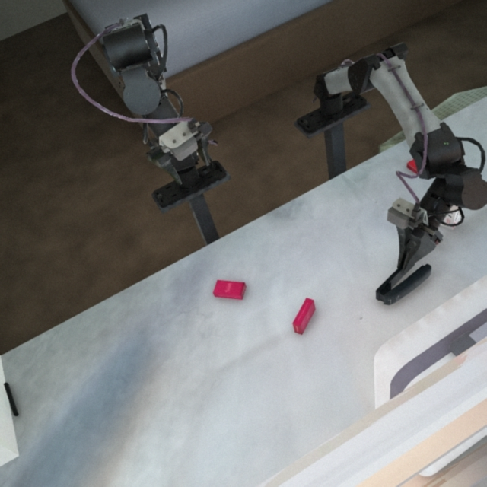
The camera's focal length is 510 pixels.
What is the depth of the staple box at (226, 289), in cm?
119.0
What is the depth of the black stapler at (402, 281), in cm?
98.2
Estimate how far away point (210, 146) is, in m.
2.480
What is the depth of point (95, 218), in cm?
231.7
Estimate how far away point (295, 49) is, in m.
2.543
